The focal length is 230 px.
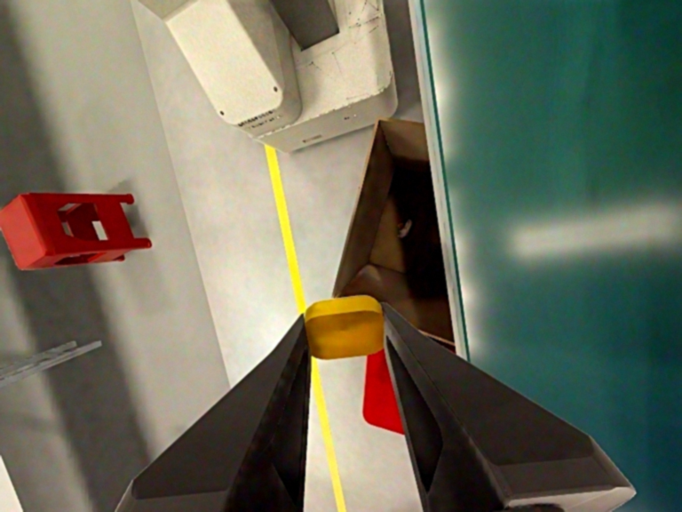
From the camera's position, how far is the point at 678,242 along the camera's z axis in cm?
10.8

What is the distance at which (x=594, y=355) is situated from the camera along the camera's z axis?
12.5 centimetres

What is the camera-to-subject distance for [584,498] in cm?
3.3

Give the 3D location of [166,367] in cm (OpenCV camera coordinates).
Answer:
(-113.7, 72.6, 149.4)

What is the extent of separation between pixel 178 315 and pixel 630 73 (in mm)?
1748

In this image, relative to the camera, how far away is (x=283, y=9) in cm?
54.6

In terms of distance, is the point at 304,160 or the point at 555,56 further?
the point at 304,160

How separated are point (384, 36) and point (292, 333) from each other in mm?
816

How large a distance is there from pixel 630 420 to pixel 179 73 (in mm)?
1656

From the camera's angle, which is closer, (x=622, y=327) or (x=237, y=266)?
(x=622, y=327)

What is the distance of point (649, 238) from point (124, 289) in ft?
6.85

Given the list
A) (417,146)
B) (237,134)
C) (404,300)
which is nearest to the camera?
(417,146)

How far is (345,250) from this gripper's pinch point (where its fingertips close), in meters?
0.40

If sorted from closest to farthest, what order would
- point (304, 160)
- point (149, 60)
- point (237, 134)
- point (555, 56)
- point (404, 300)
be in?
point (555, 56) → point (404, 300) → point (304, 160) → point (237, 134) → point (149, 60)

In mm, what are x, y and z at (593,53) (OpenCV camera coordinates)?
(117, -93, 106)

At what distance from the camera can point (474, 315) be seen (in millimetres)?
140

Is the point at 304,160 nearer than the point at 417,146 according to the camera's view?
No

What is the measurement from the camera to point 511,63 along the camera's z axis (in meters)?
0.12

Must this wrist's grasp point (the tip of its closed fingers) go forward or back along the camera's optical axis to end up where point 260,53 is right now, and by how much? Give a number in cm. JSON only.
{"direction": "forward", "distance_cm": 44.3}

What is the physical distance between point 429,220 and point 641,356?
0.80 m

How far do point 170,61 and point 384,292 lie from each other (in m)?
1.47

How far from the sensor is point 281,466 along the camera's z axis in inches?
3.07

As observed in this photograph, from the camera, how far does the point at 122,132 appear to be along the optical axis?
4.161ft

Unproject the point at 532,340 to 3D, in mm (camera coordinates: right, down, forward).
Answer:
(111, 49, 133)

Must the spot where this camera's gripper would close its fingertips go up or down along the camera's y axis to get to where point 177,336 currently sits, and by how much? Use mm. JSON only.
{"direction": "down", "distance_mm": 465}

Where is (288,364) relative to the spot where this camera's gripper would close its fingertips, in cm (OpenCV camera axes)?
(-1.8, 0.3, -4.2)

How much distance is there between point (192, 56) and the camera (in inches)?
22.58
